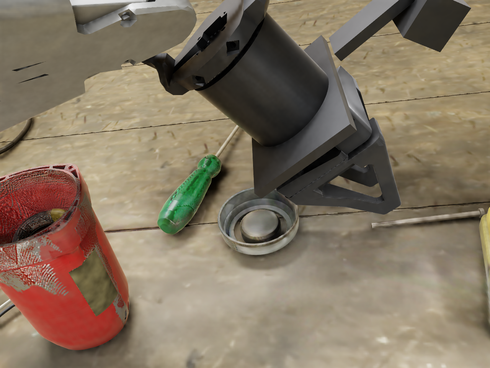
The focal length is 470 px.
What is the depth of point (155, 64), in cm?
26.8
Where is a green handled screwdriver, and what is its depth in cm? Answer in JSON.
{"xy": [188, 192], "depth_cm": 38.3}
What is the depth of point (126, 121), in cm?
52.5
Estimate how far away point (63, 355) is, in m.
0.314
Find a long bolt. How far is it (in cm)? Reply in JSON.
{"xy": [435, 218], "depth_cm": 34.9}
